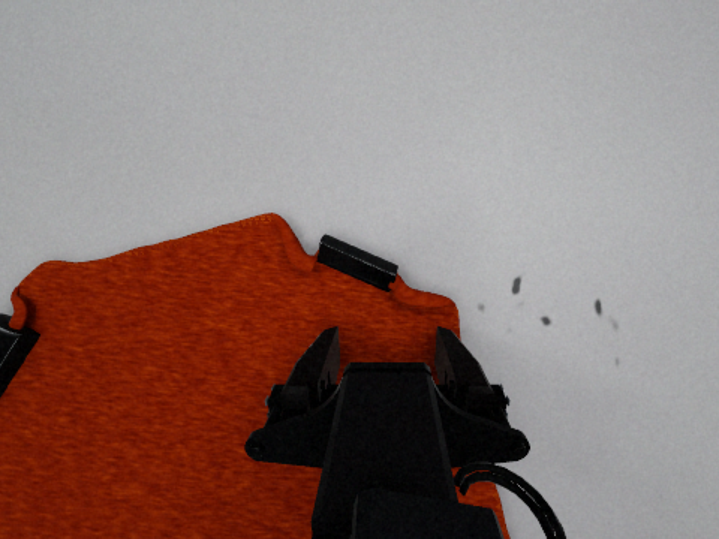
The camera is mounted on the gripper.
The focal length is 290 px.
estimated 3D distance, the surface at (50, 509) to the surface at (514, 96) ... 373 millimeters
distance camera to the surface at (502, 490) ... 165 millimeters
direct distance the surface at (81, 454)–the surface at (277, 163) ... 207 millimeters
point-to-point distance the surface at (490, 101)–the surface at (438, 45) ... 49 millimeters
